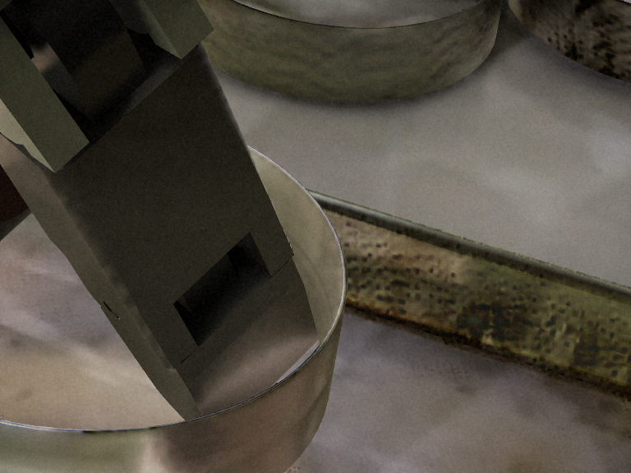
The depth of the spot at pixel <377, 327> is 51 cm.
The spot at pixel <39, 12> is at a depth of 29 cm.
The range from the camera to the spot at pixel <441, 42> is 62 cm.
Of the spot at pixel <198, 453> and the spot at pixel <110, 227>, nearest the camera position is the spot at pixel <110, 227>.
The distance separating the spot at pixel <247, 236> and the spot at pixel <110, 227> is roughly 5 cm.
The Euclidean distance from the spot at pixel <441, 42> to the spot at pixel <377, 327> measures 14 cm.
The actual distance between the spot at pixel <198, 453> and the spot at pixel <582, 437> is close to 13 cm.
